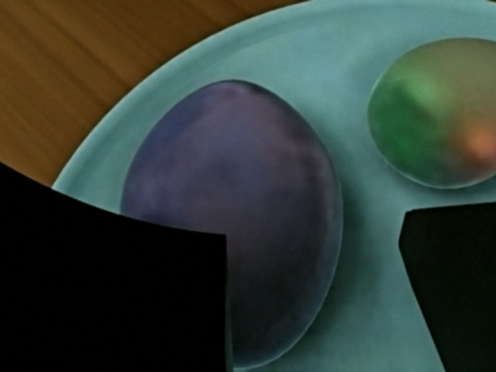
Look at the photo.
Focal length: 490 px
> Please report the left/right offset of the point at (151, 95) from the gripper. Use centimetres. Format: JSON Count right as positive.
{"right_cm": -4.0}
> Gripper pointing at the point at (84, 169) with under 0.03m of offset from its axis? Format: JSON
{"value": false}
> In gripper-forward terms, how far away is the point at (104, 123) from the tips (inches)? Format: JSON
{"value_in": 2.4}
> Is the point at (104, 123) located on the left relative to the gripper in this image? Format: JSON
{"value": true}
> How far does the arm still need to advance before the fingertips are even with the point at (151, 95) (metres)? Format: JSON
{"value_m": 0.072}
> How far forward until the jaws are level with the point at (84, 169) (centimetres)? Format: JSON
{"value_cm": 4.8}
